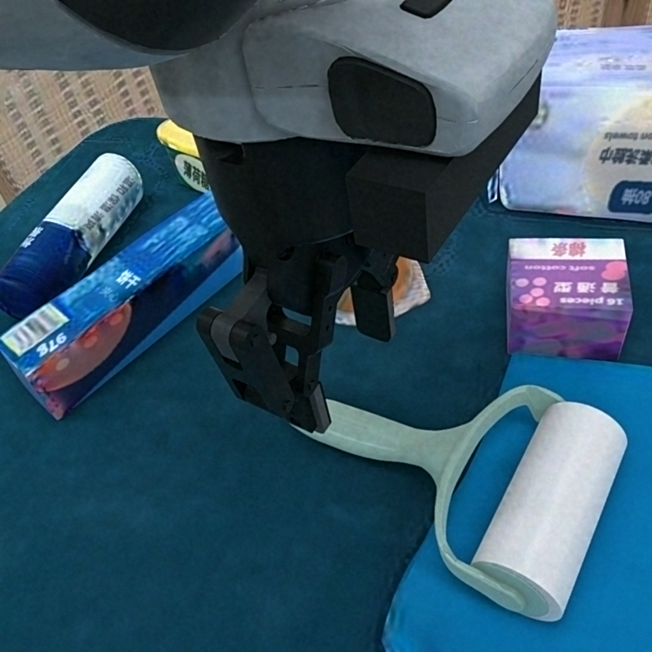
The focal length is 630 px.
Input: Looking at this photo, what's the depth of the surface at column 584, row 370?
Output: 392 millimetres.
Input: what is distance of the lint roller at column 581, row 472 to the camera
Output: About 301 millimetres.
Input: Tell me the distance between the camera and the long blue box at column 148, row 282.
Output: Roughly 448 millimetres from the viewpoint.
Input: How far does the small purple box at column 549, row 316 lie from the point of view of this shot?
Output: Roughly 381 millimetres from the viewpoint.
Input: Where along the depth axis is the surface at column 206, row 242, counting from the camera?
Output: Looks like 471 millimetres.
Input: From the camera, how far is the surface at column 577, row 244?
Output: It's about 408 millimetres away.
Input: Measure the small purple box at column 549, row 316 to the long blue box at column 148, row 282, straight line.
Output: About 269 millimetres apart.
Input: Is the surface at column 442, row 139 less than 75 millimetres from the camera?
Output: nope
